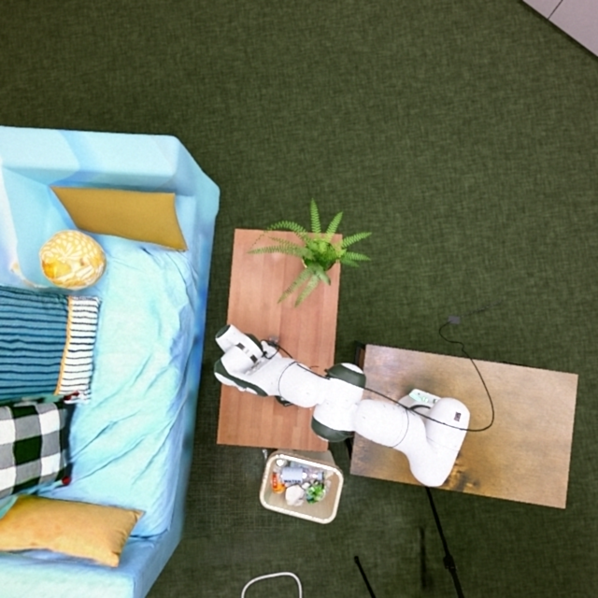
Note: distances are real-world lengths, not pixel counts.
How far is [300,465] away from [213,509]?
2.023 feet

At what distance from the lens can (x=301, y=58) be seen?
2.182 m

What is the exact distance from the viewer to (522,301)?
2.039m

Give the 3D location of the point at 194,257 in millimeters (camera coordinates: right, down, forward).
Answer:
(-484, -193, 1809)

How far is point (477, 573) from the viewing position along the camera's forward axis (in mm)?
1960

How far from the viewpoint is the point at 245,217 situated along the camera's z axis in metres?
2.136

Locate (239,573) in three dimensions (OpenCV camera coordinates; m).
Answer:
(-0.306, 1.415, 2.012)

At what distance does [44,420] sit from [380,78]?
232.4 centimetres

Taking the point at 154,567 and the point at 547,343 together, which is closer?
the point at 154,567

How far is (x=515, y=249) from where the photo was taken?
2.058 metres

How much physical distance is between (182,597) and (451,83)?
10.110ft

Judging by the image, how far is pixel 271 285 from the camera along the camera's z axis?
1.640 metres

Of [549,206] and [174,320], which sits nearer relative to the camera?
[174,320]

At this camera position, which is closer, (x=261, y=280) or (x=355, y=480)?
(x=261, y=280)

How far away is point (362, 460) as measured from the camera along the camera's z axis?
148.6 centimetres

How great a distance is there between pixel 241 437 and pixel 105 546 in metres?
0.616

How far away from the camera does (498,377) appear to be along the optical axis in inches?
58.40
